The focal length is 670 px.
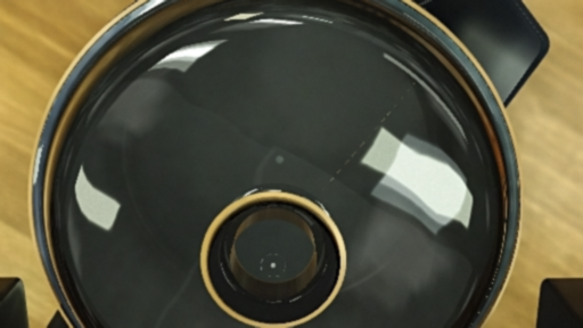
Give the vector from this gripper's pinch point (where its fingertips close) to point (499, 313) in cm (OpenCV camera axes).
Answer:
(7.8, 3.0, 12.5)

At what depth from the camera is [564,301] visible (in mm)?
97

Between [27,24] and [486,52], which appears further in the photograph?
[27,24]

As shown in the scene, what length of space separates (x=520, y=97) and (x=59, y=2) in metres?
0.15

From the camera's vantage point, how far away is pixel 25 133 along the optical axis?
0.23 metres

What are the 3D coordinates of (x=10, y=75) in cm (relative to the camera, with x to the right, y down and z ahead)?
(-9.3, -2.9, 22.2)

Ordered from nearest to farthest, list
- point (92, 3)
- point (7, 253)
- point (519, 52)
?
point (519, 52) < point (92, 3) < point (7, 253)

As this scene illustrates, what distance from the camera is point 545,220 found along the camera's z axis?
23.6 cm

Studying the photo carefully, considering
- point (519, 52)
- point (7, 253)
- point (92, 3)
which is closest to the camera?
point (519, 52)

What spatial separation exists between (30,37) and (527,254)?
186mm

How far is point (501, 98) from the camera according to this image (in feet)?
0.55

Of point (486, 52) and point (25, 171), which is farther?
point (25, 171)

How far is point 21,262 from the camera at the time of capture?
9.44 inches

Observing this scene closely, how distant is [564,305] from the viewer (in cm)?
9.6

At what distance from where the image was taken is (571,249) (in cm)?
23.9

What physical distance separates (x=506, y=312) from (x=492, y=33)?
12.2 cm

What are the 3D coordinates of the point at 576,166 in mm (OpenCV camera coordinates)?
(98, 1, 231)

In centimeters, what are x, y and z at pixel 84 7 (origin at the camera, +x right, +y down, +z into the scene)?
(-6.7, -5.1, 21.7)

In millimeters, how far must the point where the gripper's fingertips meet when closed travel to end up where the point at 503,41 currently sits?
89

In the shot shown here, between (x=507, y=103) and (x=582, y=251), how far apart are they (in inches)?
3.81

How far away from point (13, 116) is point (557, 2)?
0.602ft

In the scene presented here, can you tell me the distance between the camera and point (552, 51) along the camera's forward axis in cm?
22.0

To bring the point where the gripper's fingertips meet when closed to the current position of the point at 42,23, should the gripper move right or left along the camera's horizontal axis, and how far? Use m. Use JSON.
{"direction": "left", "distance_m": 0.079}

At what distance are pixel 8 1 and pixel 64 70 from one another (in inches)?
1.07

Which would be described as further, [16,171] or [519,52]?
[16,171]

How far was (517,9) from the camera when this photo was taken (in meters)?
0.16

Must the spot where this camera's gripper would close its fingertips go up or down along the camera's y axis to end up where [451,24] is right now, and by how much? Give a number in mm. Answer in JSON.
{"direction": "up", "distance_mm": 59}
